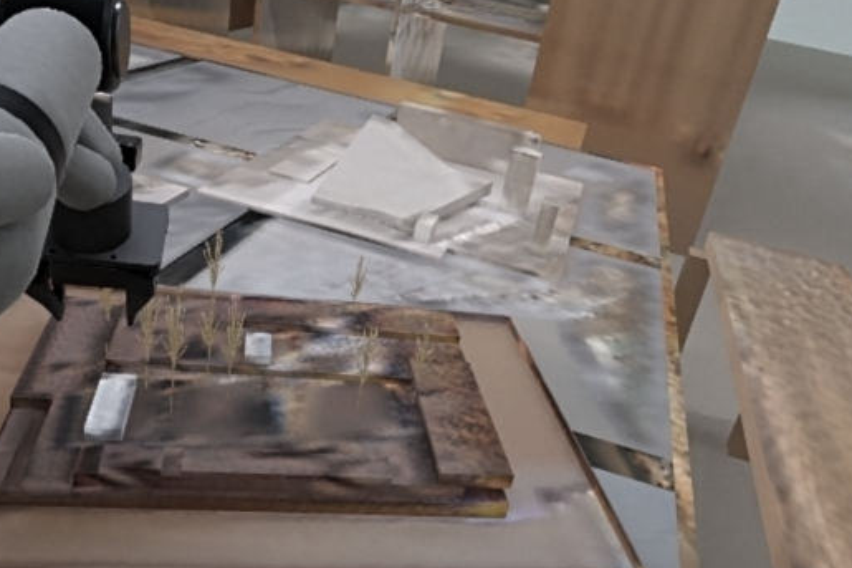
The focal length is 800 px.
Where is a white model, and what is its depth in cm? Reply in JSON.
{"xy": [427, 209], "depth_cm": 128.9}
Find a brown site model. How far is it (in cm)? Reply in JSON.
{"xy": [368, 481], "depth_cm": 66.3}
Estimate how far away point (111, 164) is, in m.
0.537
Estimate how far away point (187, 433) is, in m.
0.681
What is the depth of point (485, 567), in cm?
64.1
